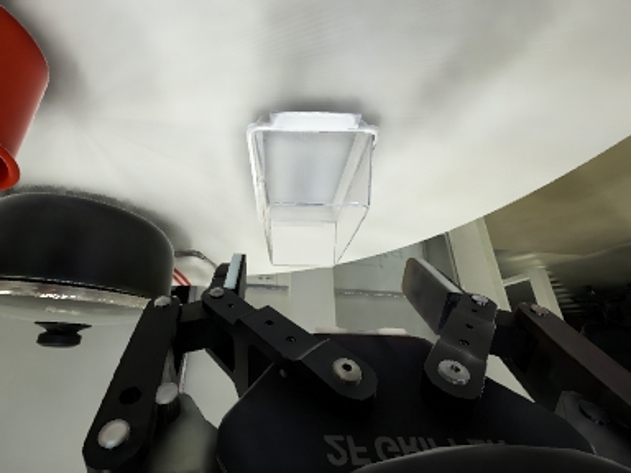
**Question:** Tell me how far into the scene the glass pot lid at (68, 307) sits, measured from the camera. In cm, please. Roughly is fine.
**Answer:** ~27 cm

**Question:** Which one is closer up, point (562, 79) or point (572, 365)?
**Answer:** Point (572, 365)

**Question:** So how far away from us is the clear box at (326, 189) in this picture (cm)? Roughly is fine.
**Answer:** ~21 cm

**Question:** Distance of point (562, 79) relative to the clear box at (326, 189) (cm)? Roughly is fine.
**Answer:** ~18 cm

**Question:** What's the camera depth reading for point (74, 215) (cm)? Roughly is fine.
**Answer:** ~28 cm

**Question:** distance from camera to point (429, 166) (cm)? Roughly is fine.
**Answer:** ~30 cm

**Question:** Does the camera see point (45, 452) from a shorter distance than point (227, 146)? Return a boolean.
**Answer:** False

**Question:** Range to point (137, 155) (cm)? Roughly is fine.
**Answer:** ~25 cm

